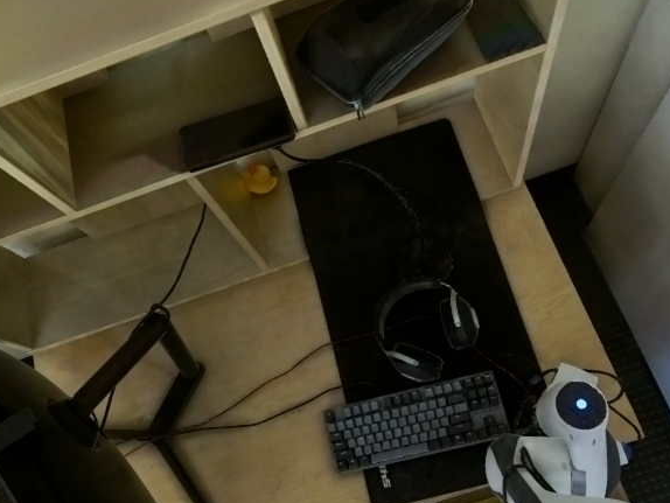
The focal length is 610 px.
Query: How far from the camera would you say the point at (x=462, y=193) is in centimetres? Number only.
Result: 137.6
Query: Taking the point at (x=231, y=58) as the closer one, how much farther is the point at (x=643, y=482) in centimetres? Number only.
Result: 77.6
Query: Given the black case at pixel (x=349, y=63) and the point at (x=578, y=240), return the one farther from the camera.
Result: point at (x=578, y=240)
Query: Which is closer to the camera if you compare the point at (x=447, y=360) and the point at (x=525, y=438)?
Result: point at (x=525, y=438)
Query: Report the depth value at the point at (x=332, y=72). Use centimetres. Number only.
Result: 86.9
Query: What distance is there between the point at (x=643, y=482) and the point at (x=447, y=360) in centimetres? Number only.
Result: 98.1
